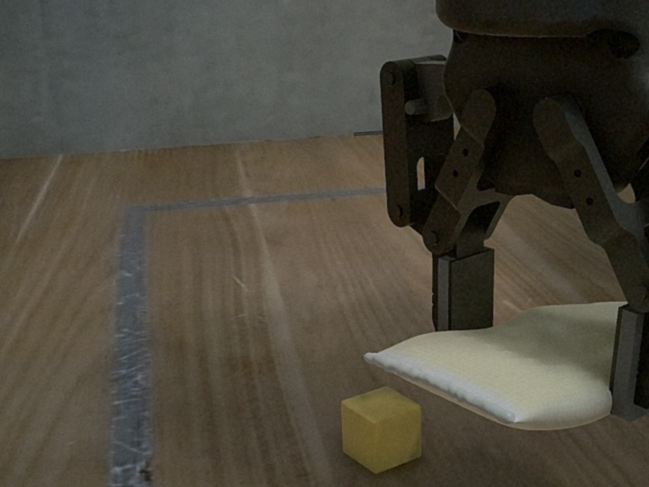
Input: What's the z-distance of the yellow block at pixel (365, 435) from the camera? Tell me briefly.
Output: Depth: 454 millimeters.
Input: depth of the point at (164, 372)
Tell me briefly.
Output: Approximately 563 millimeters.
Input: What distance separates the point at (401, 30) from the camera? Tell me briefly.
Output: 1086 millimeters, roughly.
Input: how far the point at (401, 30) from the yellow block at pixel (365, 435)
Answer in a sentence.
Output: It comes to 700 millimeters.
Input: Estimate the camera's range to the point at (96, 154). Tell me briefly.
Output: About 1063 millimeters from the camera.
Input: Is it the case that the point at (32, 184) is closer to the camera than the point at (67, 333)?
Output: no
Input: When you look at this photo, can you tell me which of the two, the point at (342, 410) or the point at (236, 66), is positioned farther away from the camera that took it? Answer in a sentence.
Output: That's the point at (236, 66).
